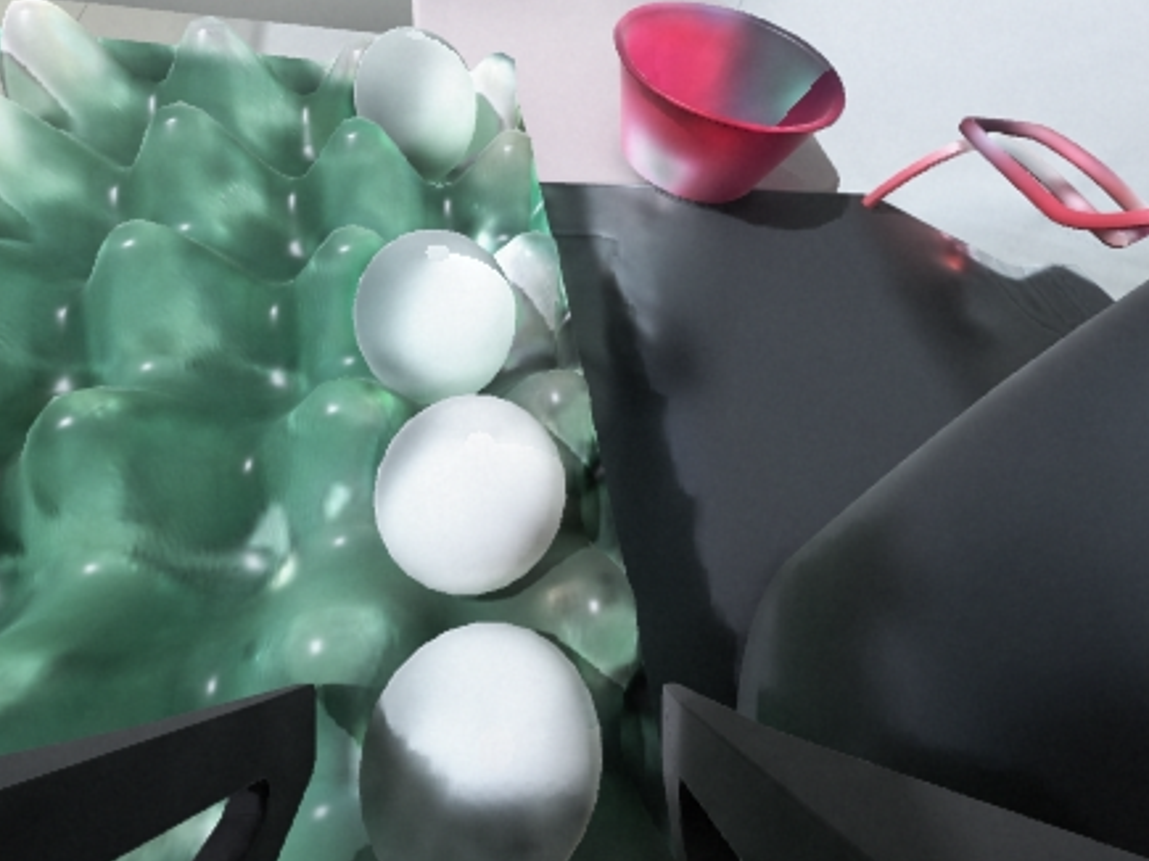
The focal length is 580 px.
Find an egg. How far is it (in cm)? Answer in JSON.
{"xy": [519, 761], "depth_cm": 8.5}
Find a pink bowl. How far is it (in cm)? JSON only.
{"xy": [735, 96], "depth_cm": 40.2}
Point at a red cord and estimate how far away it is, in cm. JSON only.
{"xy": [1052, 191], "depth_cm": 30.8}
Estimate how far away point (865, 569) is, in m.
0.131
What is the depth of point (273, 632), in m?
0.109
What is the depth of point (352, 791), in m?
0.109
